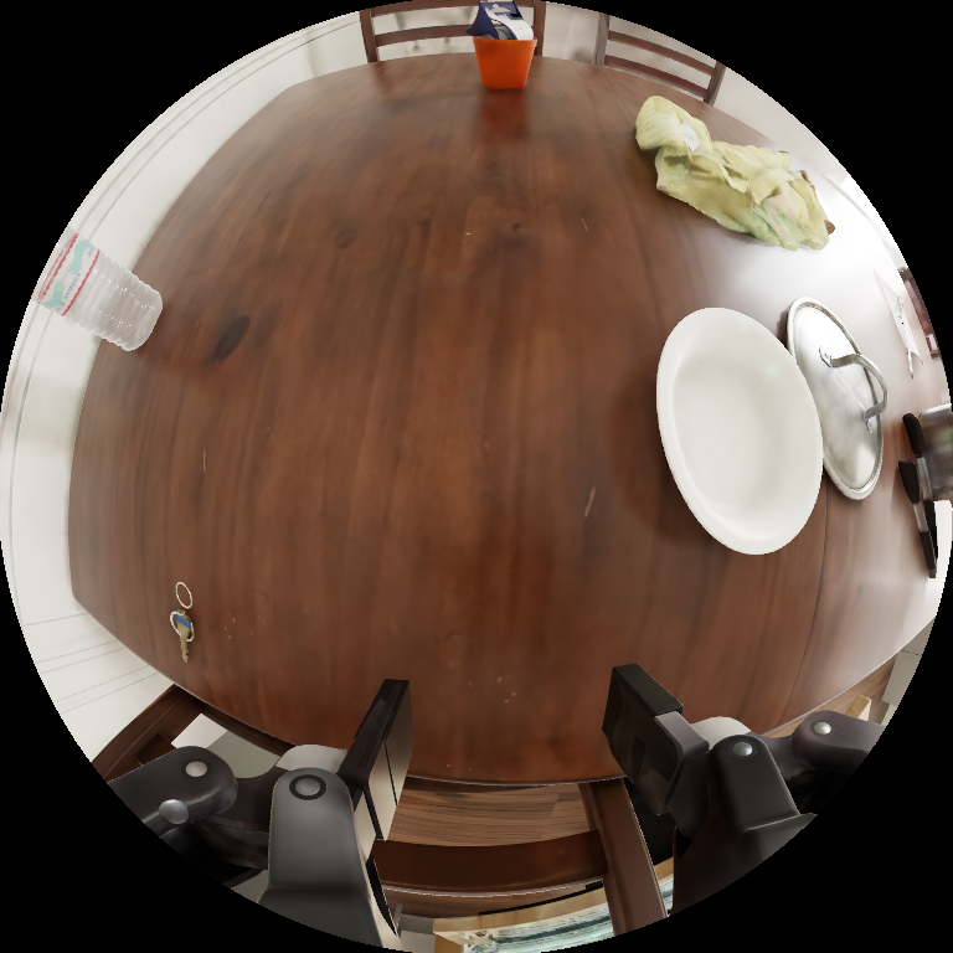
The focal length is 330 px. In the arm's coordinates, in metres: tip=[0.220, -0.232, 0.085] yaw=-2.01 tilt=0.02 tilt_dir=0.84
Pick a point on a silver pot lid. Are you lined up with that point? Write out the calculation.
Silver pot lid: at (841, 400)
Where the gripper would land: (498, 618)
Error right in the picture ≈ 0.296 m
Error up in the picture ≈ 0.132 m
Picture right, in the arm's axes = (cos(yaw), sin(yaw)) = (cos(-2.01), sin(-2.01)) = (-0.425, -0.905)
Picture up, in the arm's axes = (-sin(yaw), cos(yaw)) = (0.905, -0.425)
Move = error right × picture right + error up × picture up = 0.296 × (-0.425, -0.905) + 0.132 × (0.905, -0.425) = (-0.006, -0.324) m
Goal = tip + move = (0.220, -0.232) + (-0.006, -0.324) = (0.214, -0.556) m
Distance to move = √((-0.006)² + (-0.324)²) = 0.324 m
Lined up (within 0.02 m)? 0.324 ≥ 0.02, so no
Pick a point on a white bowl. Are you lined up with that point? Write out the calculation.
White bowl: at (733, 387)
Where the gripper would land: (498, 618)
Error right in the picture ≈ 0.153 m
Error up in the picture ≈ 0.127 m
Picture right, in the arm's axes = (cos(yaw), sin(yaw)) = (cos(-2.01), sin(-2.01)) = (-0.425, -0.905)
Picture up, in the arm's axes = (-sin(yaw), cos(yaw)) = (0.905, -0.425)
Move = error right × picture right + error up × picture up = 0.153 × (-0.425, -0.905) + 0.127 × (0.905, -0.425) = (0.050, -0.192) m
Goal = tip + move = (0.220, -0.232) + (0.050, -0.192) = (0.270, -0.424) m
Distance to move = √(0.050² + (-0.192)²) = 0.198 m
Lined up (within 0.02 m)? 0.198 ≥ 0.02, so no
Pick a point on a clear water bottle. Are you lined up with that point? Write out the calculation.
Clear water bottle: at (145, 307)
Where the gripper would land: (498, 618)
Error right in the picture ≈ -0.301 m
Error up in the picture ≈ 0.220 m
Picture right, in the arm's axes = (cos(yaw), sin(yaw)) = (cos(-2.01), sin(-2.01)) = (-0.425, -0.905)
Picture up, in the arm's axes = (-sin(yaw), cos(yaw)) = (0.905, -0.425)
Move = error right × picture right + error up × picture up = -0.301 × (-0.425, -0.905) + 0.220 × (0.905, -0.425) = (0.327, 0.179) m
Goal = tip + move = (0.220, -0.232) + (0.327, 0.179) = (0.547, -0.053) m
Distance to move = √(0.327² + 0.179²) = 0.373 m
Lined up (within 0.02 m)? 0.373 ≥ 0.02, so no
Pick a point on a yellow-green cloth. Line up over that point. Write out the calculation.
Yellow-green cloth: at (725, 195)
Where the gripper would land: (498, 618)
Error right in the picture ≈ 0.213 m
Error up in the picture ≈ 0.321 m
Picture right, in the arm's axes = (cos(yaw), sin(yaw)) = (cos(-2.01), sin(-2.01)) = (-0.425, -0.905)
Picture up, in the arm's axes = (-sin(yaw), cos(yaw)) = (0.905, -0.425)
Move = error right × picture right + error up × picture up = 0.213 × (-0.425, -0.905) + 0.321 × (0.905, -0.425) = (0.200, -0.329) m
Goal = tip + move = (0.220, -0.232) + (0.200, -0.329) = (0.420, -0.561) m
Distance to move = √(0.200² + (-0.329)²) = 0.385 m
Lined up before moving (within 0.02 m)? 0.385 ≥ 0.02, so no
